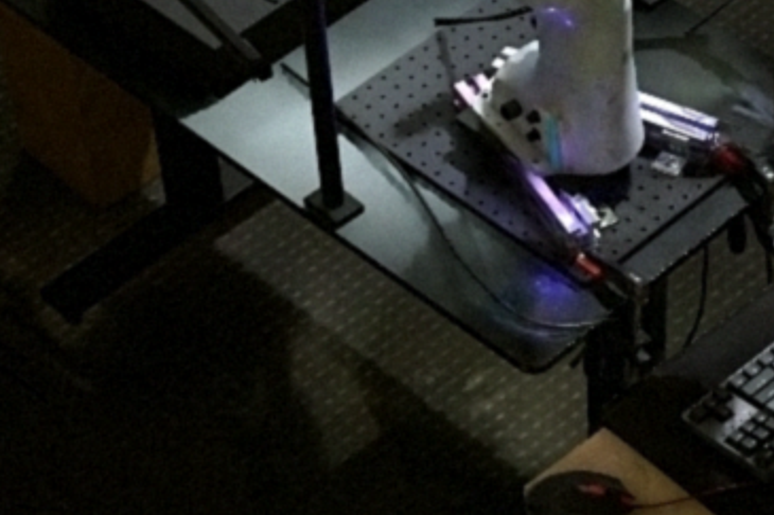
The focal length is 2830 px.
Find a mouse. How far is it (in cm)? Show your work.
Location: (579, 490)
Edge pixels: (524, 501), (633, 497)
Span in the image = sqrt((633 - 524)^2 + (501 - 497)^2) = 109 px
Real span ≈ 12.0 cm
Distance = focal length * real span / span in the image = 2830 * 12.0 / 109 = 311.6 cm
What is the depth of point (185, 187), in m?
4.38
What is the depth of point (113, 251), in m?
4.39
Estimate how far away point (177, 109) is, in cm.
365.1
